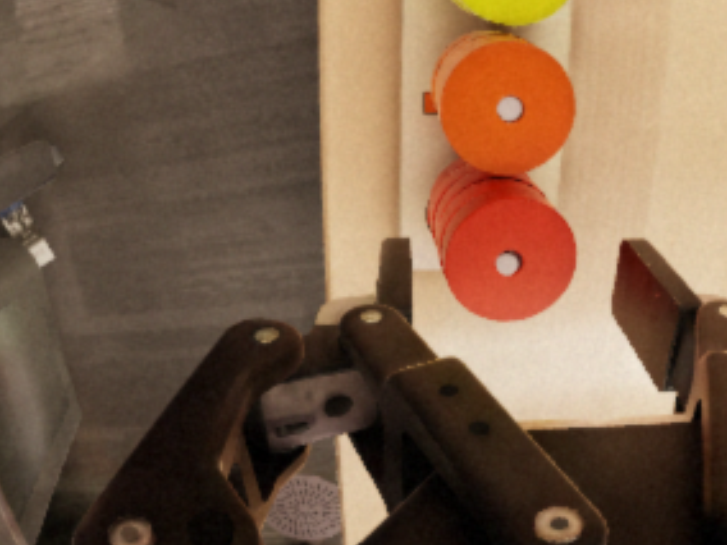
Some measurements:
Depth of the orange disc located at (467,131) from the viewer, in meters? Just the number.
=> 0.167
Find the depth of the red disc located at (467,229). Use meters. Just the number.
=> 0.168
How far back from the lens is the spot at pixel (597,70), in meters? Just the number.
=> 0.209
